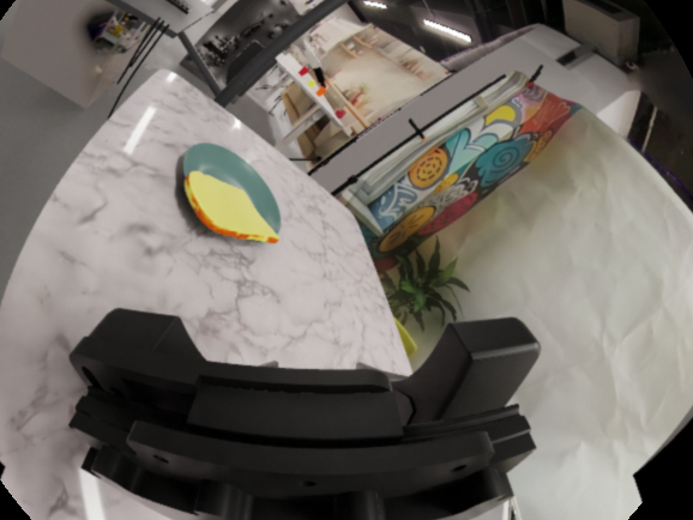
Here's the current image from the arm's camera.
The distance from the fingertips to the yellow toast slice seen at (240,218) is 0.228 metres.
Relative to the gripper, the spot at (67,183) is on the left.
The horizontal offset in the image from the tool tip to the spot at (335,262) is 0.024 metres right.
For the fingertips to be even with the spot at (67,183), the arm must advance 0.079 metres.
